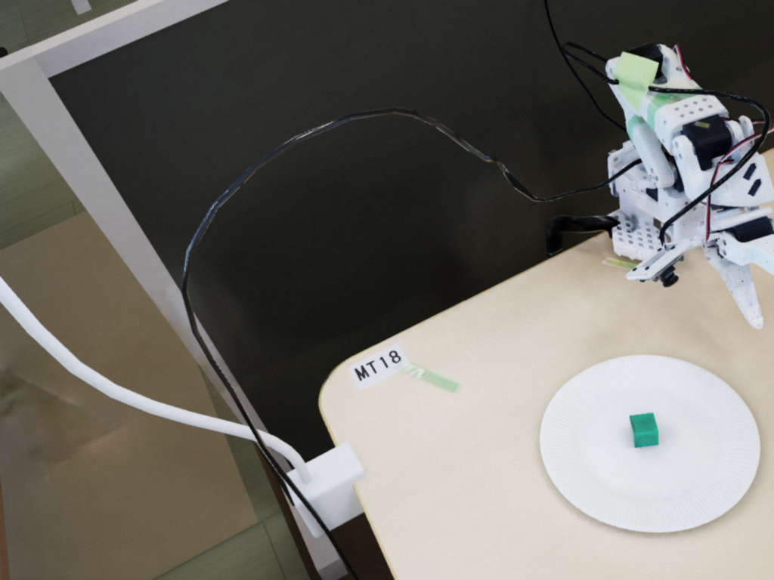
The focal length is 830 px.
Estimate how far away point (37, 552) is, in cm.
171.7
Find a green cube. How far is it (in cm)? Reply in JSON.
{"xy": [642, 430], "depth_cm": 69.6}
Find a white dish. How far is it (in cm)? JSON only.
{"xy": [600, 408], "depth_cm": 74.8}
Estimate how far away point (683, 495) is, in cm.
66.9
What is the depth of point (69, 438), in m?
1.930
